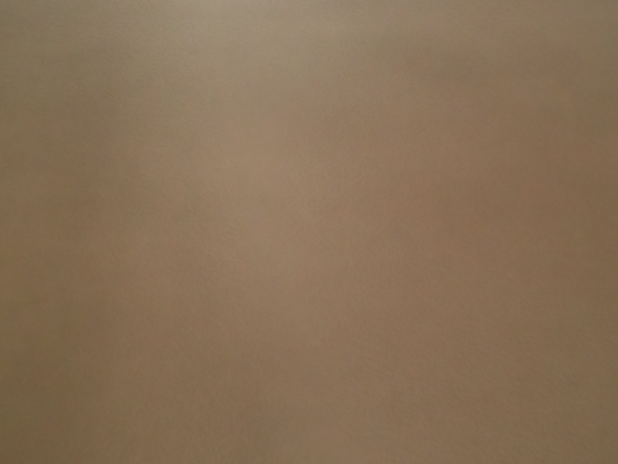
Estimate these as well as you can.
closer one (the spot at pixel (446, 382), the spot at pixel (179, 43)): the spot at pixel (446, 382)
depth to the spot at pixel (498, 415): 279 millimeters
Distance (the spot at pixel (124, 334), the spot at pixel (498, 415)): 148 millimeters
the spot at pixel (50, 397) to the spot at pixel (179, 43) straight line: 322 millimeters
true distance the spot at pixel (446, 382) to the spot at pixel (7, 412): 160 millimeters
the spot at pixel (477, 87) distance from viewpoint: 492 millimeters
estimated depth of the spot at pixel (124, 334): 311 millimeters
